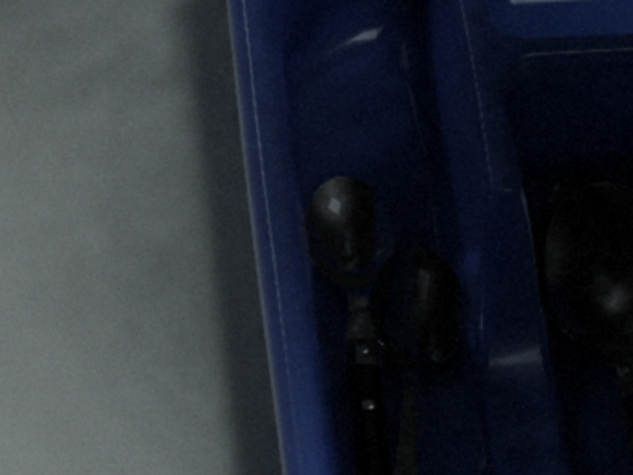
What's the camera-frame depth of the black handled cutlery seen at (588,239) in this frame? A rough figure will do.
About 1.5 m
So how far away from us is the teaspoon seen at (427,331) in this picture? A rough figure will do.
About 1.5 m
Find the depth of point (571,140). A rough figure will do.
About 1.5 m
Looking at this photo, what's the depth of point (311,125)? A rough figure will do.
About 1.5 m
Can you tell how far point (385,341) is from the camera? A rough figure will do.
About 1.4 m
